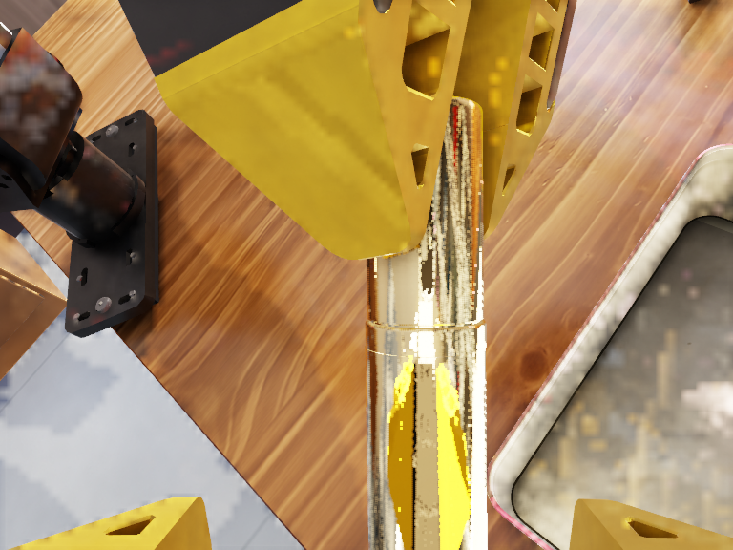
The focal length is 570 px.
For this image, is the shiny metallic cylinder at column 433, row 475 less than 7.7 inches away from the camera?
Yes.
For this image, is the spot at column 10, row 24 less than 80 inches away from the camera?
Yes.
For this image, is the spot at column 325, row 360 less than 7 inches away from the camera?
No.
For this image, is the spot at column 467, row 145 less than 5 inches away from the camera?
Yes.
